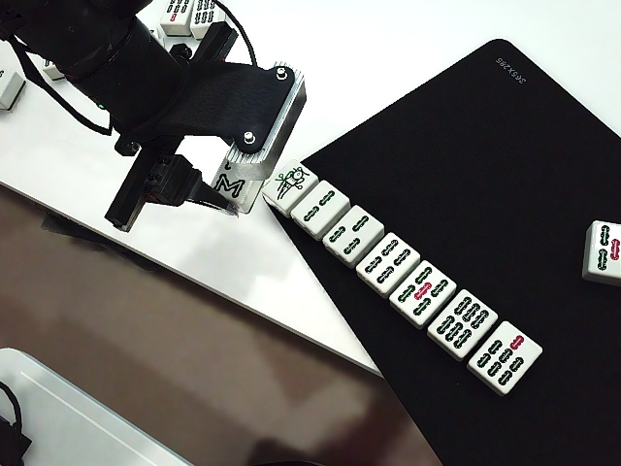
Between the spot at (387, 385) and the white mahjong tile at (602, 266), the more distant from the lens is the spot at (387, 385).
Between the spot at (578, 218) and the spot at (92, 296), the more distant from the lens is the spot at (92, 296).
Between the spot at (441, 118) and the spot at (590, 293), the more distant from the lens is the spot at (441, 118).
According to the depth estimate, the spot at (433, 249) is 448 millimetres from the camera.
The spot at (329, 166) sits 498 millimetres from the camera.
